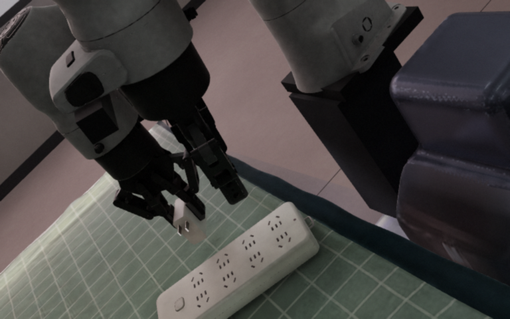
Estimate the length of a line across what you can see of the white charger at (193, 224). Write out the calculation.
True span ≈ 5.2 cm
Opposite edges: (174, 214), (206, 231)
Apparent span = √((206 − 174)² + (231 − 214)²) = 36 px
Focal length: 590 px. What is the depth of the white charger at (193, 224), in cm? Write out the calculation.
Depth = focal length × true span / apparent span = 590 × 5.2 / 36 = 85.2 cm
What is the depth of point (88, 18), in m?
0.445
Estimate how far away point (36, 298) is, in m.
1.060
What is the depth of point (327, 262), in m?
0.694
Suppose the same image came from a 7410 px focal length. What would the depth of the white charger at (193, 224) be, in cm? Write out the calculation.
Depth = focal length × true span / apparent span = 7410 × 5.2 / 36 = 1070.3 cm
